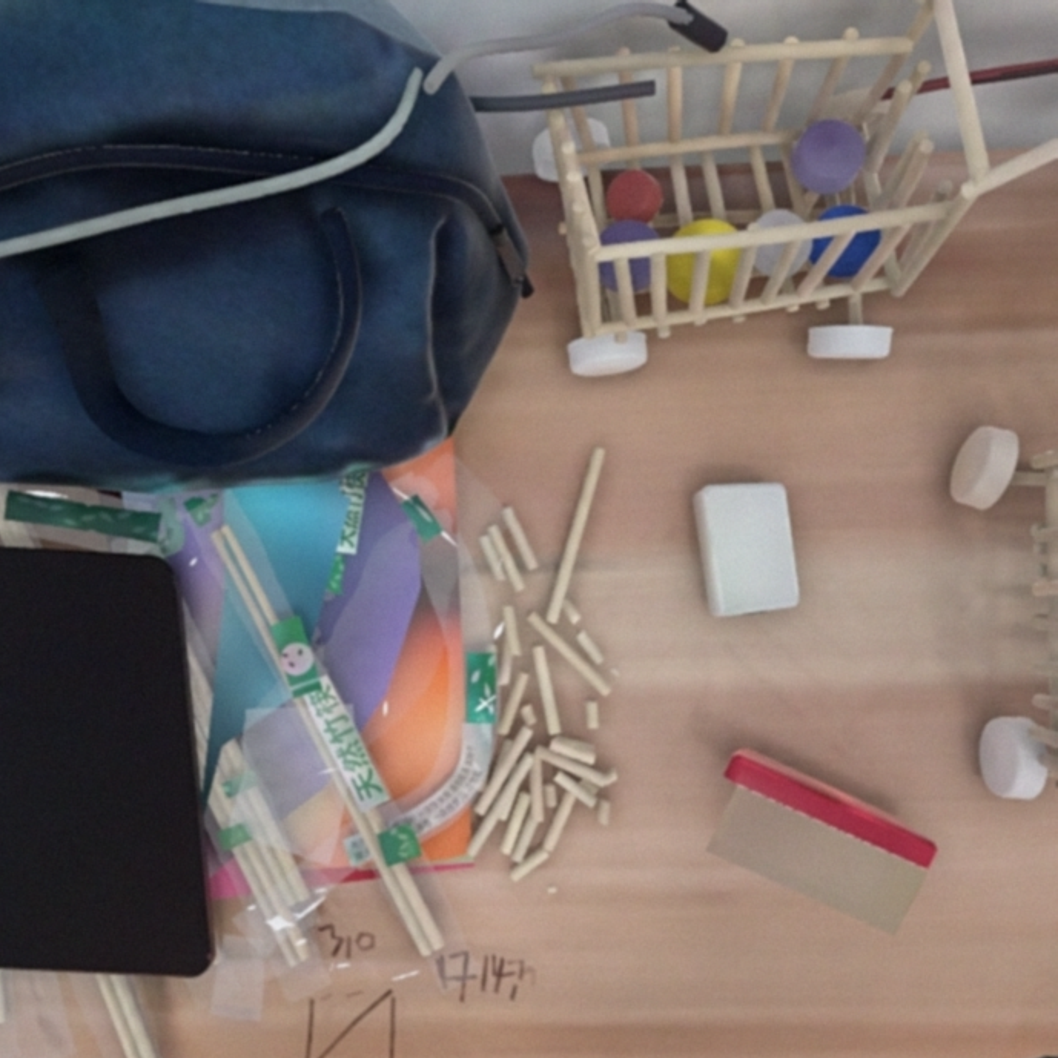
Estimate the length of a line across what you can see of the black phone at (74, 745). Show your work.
True span ≈ 17.1 cm
Endpoints: (60, 549), (91, 973)
Apparent span = √((91 − 60)² + (973 − 549)²) = 425 px
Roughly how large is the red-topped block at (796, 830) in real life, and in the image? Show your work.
True span ≈ 7.9 cm
Endpoints: (729, 800), (919, 886)
Apparent span = √((919 − 729)² + (886 − 800)²) = 209 px
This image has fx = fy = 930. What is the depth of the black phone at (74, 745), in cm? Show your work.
Distance from the camera = focal length × true span ÷ apparent span = 930 × 17.1 ÷ 425 = 37.4 cm
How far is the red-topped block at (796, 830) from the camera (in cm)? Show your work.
Distance from the camera = focal length × true span ÷ apparent span = 930 × 7.9 ÷ 209 = 35.2 cm
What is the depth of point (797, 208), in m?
0.357
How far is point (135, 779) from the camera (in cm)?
37.7
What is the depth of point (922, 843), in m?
0.348
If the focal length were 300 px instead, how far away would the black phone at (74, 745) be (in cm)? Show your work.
Distance from the camera = focal length × true span ÷ apparent span = 300 × 17.1 ÷ 425 = 12.1 cm
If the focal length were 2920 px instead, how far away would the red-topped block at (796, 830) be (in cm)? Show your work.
Distance from the camera = focal length × true span ÷ apparent span = 2920 × 7.9 ÷ 209 = 110.4 cm
